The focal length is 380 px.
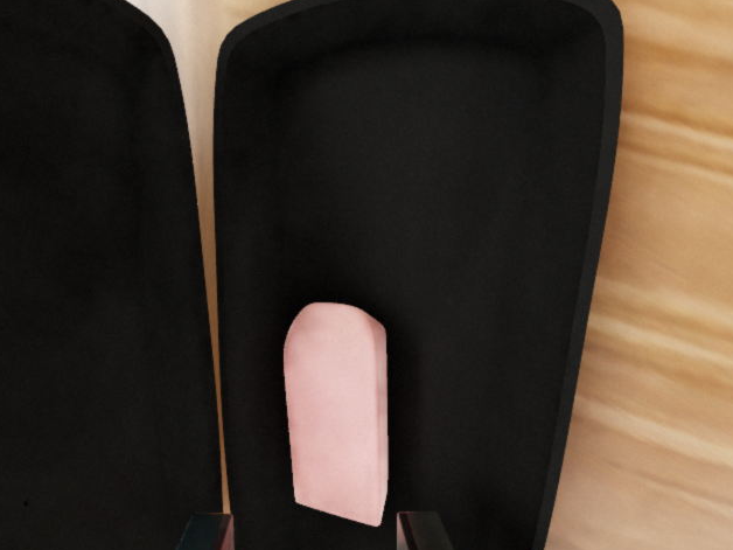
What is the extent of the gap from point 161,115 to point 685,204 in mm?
97

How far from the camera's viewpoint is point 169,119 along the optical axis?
0.196 feet

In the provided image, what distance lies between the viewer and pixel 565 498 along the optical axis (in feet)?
0.337

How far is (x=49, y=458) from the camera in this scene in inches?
2.47

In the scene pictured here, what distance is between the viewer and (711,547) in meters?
0.104

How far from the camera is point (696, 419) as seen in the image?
0.094 m

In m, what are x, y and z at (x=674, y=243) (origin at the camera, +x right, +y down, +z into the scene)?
(0.057, -0.007, 0.082)

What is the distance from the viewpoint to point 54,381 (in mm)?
60

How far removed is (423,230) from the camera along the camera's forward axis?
0.252 feet

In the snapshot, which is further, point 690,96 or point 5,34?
point 690,96

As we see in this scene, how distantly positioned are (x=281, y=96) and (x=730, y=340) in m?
0.101

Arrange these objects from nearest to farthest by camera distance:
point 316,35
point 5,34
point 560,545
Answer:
point 5,34 → point 316,35 → point 560,545

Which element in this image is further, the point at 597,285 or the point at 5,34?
the point at 597,285

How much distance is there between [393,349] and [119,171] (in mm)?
66

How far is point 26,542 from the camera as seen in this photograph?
62mm

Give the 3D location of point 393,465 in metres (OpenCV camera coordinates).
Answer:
(0.004, 0.045, 0.098)

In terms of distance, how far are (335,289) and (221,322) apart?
26 mm

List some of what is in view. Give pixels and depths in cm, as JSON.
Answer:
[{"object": "pink eraser", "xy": [342, 384], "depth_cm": 7.9}]
